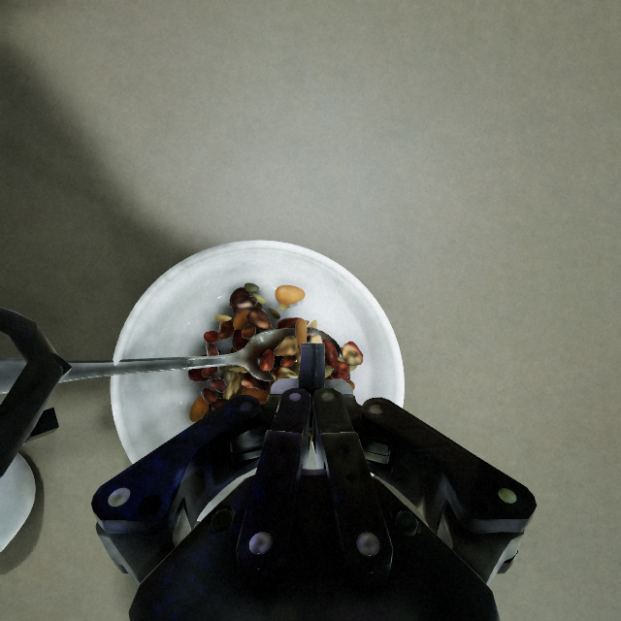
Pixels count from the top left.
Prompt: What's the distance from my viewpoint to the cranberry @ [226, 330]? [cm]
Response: 23.8 centimeters

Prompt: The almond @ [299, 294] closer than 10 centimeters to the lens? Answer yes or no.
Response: No

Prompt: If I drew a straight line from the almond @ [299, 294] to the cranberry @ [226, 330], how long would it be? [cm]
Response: 5.5 centimeters

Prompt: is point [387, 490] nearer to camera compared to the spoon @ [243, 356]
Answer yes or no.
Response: Yes

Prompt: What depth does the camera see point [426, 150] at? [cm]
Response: 26.3 centimeters

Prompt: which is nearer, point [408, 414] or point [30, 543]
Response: Point [408, 414]

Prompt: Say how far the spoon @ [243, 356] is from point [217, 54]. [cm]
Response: 21.1 centimeters

